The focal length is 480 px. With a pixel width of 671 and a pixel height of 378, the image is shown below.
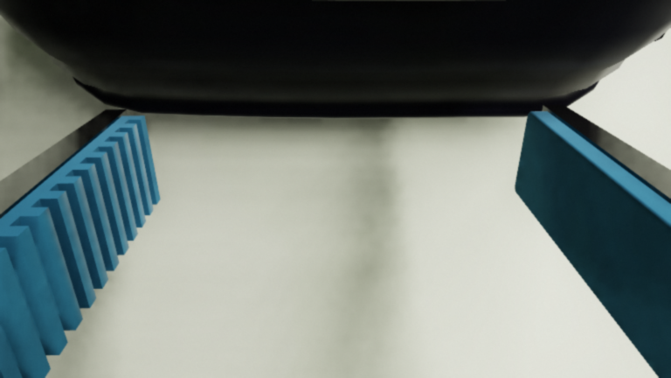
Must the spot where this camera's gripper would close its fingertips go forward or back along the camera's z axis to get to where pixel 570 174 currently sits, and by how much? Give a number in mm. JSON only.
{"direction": "back", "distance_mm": 18}

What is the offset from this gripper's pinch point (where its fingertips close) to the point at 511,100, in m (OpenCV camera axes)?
(0.040, -0.014, 0.024)

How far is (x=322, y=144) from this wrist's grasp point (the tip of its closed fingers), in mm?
51

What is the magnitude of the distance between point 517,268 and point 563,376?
0.03m

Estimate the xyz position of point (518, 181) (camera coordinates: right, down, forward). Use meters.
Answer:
(0.034, -0.001, 0.089)

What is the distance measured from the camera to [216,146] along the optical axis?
0.14 meters

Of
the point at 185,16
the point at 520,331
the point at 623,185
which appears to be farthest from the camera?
the point at 520,331

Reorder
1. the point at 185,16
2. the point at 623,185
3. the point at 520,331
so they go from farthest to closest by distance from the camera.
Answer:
the point at 520,331 > the point at 185,16 > the point at 623,185

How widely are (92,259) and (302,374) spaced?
0.238ft

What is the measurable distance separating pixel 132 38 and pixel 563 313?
11.9 cm

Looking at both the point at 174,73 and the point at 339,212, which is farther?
the point at 339,212

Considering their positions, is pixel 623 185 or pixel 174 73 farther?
pixel 174 73

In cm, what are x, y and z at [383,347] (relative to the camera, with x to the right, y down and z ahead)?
(1.2, 4.0, 12.3)

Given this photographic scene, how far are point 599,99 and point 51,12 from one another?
0.14m

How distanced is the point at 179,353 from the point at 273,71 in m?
0.08

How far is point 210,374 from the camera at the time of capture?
0.398 feet

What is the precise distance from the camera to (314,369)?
0.12m

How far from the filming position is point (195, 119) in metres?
0.14

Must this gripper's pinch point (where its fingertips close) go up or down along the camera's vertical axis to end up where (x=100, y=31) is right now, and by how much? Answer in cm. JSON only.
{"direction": "up", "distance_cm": 2.0}

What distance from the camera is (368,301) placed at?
12.6cm

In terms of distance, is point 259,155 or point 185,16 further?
point 259,155

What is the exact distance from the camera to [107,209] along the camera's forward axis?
0.07 metres

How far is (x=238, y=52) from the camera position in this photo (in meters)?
0.09

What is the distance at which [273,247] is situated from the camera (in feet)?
0.43

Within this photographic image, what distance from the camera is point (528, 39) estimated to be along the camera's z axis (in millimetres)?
83

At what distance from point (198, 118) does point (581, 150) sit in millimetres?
104

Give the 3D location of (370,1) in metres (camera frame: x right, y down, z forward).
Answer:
(0.005, -0.030, 0.076)
